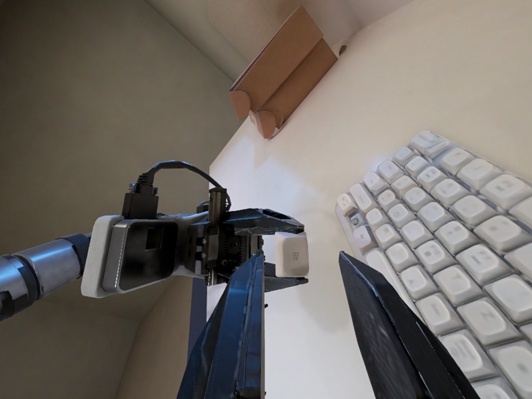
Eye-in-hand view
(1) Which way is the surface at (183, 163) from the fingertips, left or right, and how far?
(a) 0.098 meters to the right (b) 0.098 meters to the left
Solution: (b)
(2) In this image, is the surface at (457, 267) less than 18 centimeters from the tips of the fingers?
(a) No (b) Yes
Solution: (b)
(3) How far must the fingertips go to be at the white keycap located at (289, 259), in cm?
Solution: 1.0 centimeters
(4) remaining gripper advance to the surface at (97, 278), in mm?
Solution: 11 millimeters
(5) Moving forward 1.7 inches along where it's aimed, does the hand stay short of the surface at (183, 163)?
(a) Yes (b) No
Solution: (a)
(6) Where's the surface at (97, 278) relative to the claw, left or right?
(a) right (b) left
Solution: (b)
